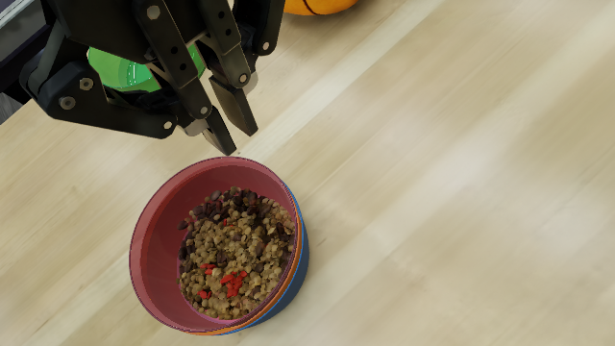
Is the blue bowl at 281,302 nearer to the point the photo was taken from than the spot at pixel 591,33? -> yep
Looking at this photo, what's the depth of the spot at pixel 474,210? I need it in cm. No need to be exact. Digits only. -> 31
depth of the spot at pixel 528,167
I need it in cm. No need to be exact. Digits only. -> 31
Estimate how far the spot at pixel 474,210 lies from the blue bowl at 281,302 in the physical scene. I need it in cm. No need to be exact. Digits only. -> 15
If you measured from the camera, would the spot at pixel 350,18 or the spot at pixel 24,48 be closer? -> spot at pixel 350,18
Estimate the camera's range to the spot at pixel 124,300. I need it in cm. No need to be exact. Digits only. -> 37
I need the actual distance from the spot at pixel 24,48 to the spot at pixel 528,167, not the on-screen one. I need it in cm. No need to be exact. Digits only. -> 75
